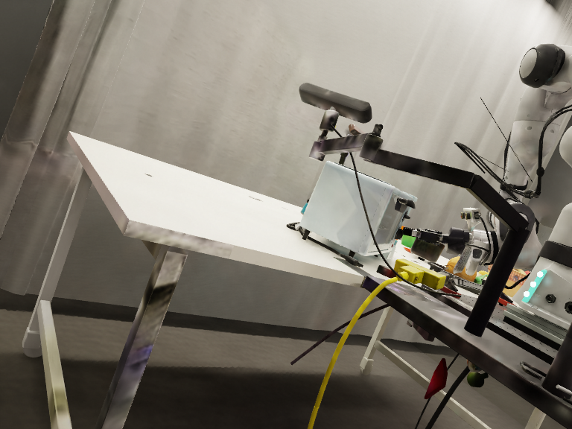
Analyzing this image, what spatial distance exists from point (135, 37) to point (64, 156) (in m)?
0.518

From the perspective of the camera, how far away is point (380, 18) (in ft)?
7.271

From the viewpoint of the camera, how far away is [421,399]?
8.049 feet

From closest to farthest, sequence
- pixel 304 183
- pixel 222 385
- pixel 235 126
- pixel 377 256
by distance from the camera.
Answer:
1. pixel 377 256
2. pixel 222 385
3. pixel 235 126
4. pixel 304 183

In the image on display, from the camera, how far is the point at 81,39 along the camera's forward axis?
161.9cm

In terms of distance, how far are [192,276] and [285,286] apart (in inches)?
21.29

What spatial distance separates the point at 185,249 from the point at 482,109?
8.379ft

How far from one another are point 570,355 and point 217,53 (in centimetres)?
167.0

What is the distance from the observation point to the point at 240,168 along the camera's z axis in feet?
6.801

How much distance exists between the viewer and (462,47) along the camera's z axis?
2.549 m

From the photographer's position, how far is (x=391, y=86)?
93.56 inches

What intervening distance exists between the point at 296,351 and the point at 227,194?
130.3 cm

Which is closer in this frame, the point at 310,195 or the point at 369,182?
the point at 369,182

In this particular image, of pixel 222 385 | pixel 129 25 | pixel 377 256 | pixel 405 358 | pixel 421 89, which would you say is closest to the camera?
pixel 377 256

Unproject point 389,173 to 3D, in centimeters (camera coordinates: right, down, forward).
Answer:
(58.8, -23.4, 255.6)

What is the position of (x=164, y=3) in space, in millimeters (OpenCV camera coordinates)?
(-458, -798, 1708)

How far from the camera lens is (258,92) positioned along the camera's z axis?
2011mm

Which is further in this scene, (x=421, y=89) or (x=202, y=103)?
(x=421, y=89)

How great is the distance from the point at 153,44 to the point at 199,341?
4.285 ft

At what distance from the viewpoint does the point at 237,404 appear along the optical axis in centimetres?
172.5

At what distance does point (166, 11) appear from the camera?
1.720 metres

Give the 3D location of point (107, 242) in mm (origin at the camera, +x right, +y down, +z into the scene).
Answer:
(-737, 115, 1867)
